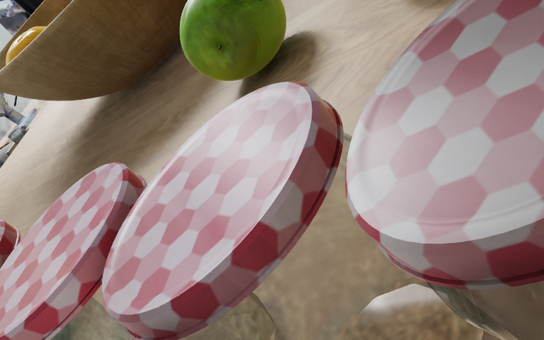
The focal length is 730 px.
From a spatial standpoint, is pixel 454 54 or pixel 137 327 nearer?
pixel 454 54

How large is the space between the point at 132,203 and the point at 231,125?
5.6 centimetres

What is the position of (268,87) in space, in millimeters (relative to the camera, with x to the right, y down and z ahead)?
(-1, -26, 226)

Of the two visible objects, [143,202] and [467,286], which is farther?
[143,202]

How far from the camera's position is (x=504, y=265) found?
0.384 ft

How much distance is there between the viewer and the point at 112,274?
0.215 meters

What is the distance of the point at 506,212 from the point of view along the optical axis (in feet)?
0.381

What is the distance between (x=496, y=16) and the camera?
16.0 cm

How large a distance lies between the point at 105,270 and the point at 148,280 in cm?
3.0

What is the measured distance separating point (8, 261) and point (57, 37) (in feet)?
1.296

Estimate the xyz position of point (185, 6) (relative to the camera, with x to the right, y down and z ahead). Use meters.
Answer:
(-0.060, -0.115, 0.510)

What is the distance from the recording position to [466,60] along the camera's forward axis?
0.512ft

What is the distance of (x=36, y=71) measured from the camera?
0.689m

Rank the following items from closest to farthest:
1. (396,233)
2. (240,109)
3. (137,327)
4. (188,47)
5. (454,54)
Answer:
(396,233)
(454,54)
(137,327)
(240,109)
(188,47)

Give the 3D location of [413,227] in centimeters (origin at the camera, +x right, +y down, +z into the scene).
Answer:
(2.5, 1.0, 13.0)

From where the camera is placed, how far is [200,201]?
0.207 m

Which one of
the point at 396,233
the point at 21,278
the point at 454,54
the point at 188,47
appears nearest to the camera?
the point at 396,233

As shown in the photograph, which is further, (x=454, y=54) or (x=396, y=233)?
(x=454, y=54)

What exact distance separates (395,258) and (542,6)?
6.0cm

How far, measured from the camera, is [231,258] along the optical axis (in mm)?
172

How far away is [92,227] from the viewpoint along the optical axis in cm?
25.9

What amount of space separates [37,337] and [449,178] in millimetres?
167
